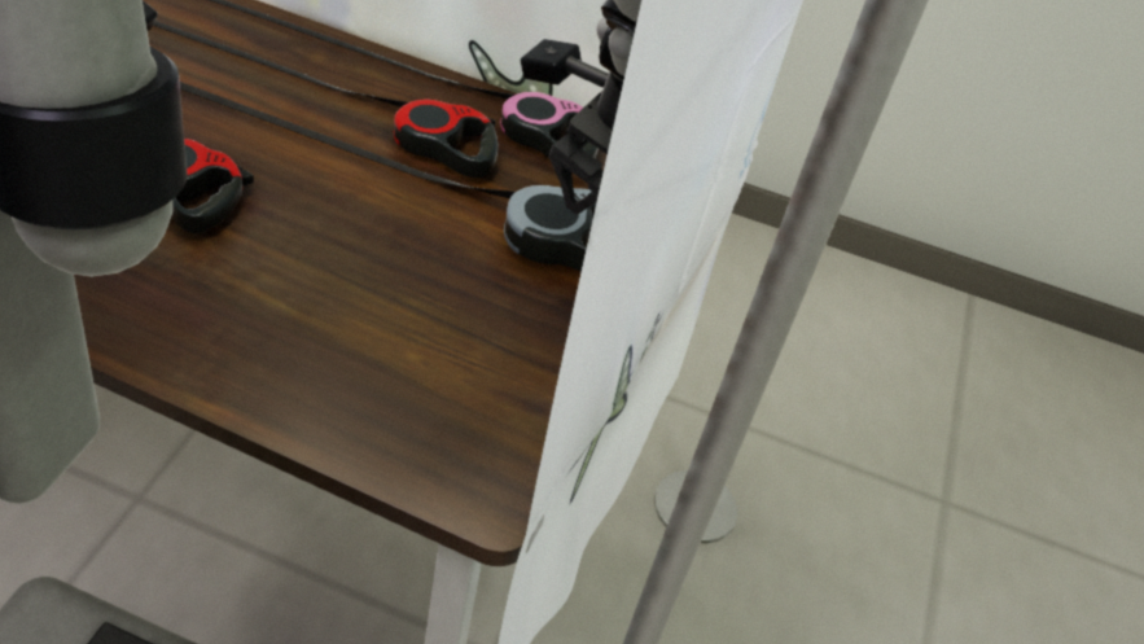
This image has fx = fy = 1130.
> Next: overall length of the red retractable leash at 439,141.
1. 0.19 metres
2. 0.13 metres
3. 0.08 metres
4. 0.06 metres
2
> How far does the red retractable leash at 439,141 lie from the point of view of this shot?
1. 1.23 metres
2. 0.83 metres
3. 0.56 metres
1
